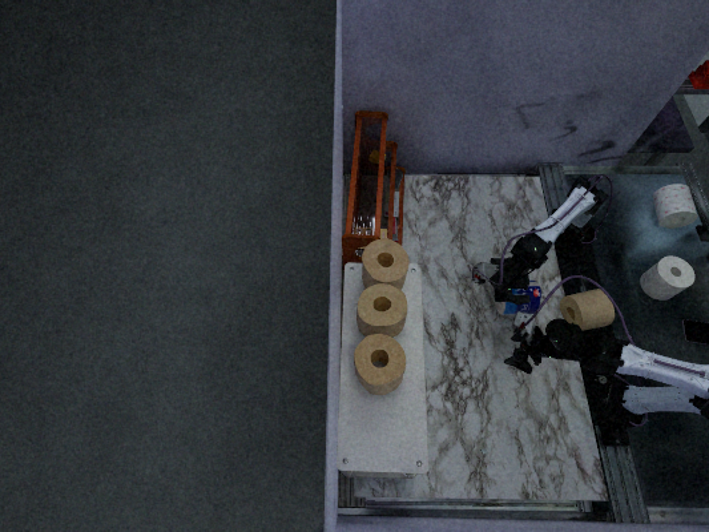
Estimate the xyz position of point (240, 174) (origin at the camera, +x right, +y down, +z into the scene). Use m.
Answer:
(-0.678, -0.538, 2.749)

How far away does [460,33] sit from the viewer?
1.304 m

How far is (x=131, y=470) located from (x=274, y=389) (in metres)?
0.701

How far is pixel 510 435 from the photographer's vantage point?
4.508 feet

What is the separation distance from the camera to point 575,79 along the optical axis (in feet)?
4.777

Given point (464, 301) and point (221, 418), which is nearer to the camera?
point (464, 301)

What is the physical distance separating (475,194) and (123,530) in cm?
197.2

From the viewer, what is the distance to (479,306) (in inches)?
61.19

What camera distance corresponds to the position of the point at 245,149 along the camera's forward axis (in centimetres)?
283.5

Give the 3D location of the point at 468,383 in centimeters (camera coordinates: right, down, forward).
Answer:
(34.9, 36.0, 144.0)

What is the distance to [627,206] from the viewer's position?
1735mm

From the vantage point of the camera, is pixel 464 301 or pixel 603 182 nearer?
pixel 464 301

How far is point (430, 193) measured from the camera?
69.11 inches

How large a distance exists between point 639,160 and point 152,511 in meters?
3.166

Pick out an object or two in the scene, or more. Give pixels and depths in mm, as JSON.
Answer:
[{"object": "wooden rack", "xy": [377, 206], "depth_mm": 1375}, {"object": "brown paper towel roll", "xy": [377, 264], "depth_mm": 1109}, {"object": "black phone", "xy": [708, 335], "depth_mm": 1507}, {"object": "white flowered paper roll", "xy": [675, 213], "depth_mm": 1613}]

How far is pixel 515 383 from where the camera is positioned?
1442mm

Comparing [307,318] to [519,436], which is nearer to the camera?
[519,436]

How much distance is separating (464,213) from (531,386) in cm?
63.9
